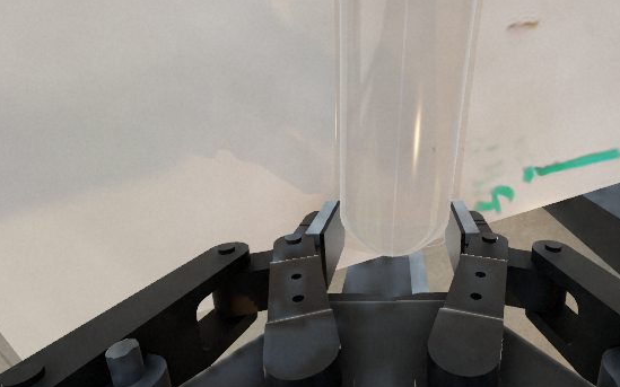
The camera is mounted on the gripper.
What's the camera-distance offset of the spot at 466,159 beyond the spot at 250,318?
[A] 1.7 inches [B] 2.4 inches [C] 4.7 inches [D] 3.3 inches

[A]

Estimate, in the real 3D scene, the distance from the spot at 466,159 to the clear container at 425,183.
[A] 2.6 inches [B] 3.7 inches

[A]

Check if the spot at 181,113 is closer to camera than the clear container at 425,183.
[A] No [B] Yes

[A]

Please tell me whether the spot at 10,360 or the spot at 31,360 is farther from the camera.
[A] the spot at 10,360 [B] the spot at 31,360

[A]

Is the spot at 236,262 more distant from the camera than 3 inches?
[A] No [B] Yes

[B]

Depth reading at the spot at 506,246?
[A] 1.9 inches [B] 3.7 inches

[B]

